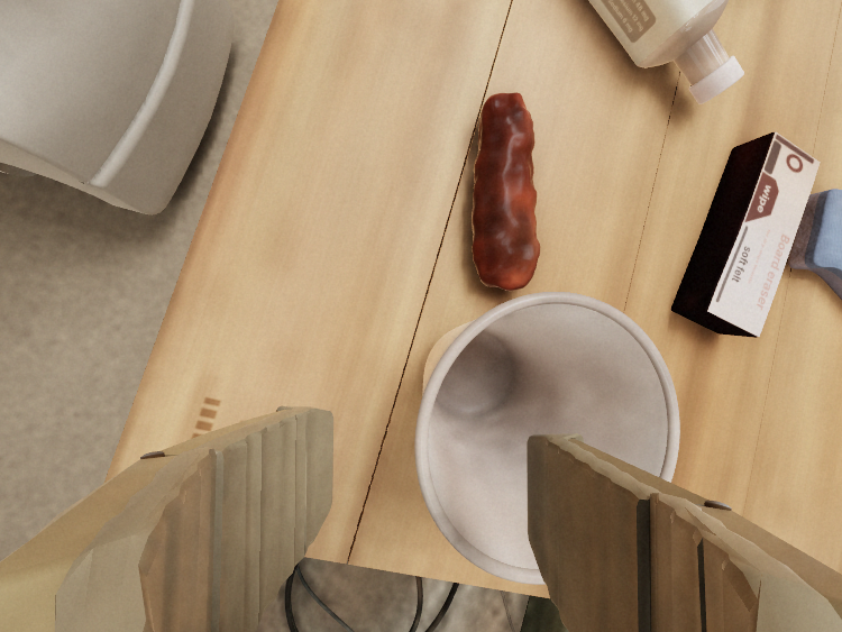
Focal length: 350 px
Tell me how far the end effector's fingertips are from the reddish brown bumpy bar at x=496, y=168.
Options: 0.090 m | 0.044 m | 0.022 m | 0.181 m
0.181 m
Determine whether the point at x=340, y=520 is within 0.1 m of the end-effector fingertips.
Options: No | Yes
No
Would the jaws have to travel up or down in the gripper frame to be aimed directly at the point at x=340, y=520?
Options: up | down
down
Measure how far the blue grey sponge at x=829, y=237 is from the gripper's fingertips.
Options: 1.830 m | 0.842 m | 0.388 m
0.388 m
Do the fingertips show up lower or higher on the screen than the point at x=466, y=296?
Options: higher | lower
lower
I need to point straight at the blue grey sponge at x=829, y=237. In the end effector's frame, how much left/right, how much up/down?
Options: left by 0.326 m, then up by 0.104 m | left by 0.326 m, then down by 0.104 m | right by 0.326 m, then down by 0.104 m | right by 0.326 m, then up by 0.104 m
right by 0.326 m, then up by 0.104 m
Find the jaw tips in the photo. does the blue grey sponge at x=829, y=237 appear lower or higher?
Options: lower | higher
higher
